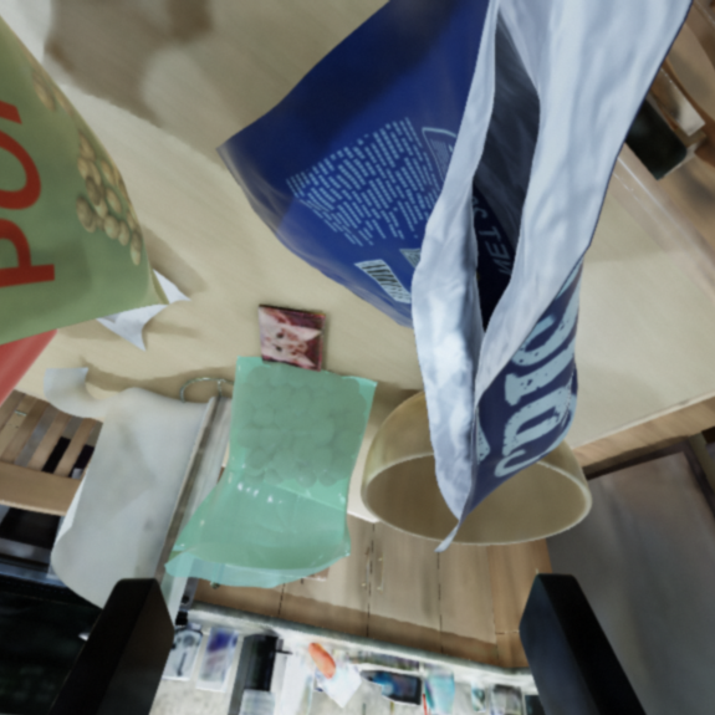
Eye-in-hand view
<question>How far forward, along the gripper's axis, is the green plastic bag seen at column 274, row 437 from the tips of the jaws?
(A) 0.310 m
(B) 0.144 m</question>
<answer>A</answer>
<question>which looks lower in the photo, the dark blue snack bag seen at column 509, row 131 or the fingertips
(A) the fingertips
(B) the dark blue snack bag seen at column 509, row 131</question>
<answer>A</answer>
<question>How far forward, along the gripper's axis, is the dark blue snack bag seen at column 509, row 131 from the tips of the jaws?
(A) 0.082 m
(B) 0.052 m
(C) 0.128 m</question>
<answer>C</answer>
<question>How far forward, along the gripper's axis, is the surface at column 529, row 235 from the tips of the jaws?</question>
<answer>0.028 m</answer>
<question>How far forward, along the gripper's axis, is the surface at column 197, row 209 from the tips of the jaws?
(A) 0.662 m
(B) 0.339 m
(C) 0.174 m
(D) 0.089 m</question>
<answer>B</answer>
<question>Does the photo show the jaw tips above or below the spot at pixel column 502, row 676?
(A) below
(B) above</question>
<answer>B</answer>
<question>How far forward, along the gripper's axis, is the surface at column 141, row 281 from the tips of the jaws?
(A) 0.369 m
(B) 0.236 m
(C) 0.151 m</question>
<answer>C</answer>
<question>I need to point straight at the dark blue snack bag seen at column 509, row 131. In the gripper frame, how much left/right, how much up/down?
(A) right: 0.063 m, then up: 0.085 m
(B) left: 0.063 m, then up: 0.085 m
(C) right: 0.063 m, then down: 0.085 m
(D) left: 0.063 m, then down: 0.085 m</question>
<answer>A</answer>
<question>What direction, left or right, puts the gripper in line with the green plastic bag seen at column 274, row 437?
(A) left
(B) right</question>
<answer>A</answer>
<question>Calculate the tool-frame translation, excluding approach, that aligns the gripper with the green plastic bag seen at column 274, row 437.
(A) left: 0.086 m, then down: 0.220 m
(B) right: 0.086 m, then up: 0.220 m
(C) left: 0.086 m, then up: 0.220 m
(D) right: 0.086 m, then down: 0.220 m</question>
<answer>A</answer>
